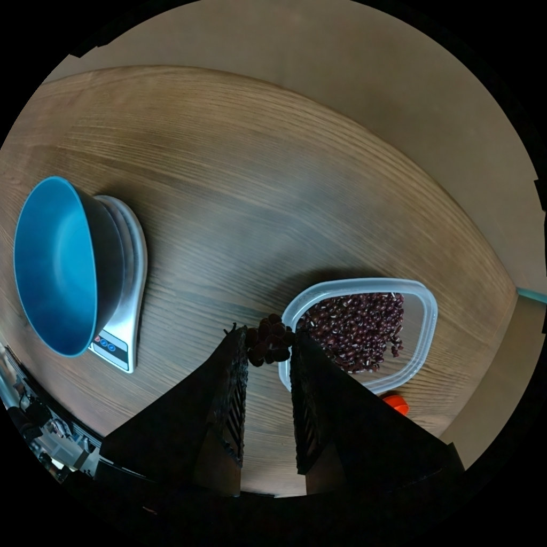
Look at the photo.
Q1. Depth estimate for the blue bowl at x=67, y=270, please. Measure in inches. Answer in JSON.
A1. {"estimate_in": 6.4}

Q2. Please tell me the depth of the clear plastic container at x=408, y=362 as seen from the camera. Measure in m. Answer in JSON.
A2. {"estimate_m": 0.182}

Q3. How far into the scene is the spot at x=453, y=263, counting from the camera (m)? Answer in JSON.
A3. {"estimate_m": 0.234}

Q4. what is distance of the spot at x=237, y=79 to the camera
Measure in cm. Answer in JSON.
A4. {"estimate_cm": 17.7}

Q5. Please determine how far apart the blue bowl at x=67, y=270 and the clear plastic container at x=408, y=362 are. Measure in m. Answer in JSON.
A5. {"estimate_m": 0.415}

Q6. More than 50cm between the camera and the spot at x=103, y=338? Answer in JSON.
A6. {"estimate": false}

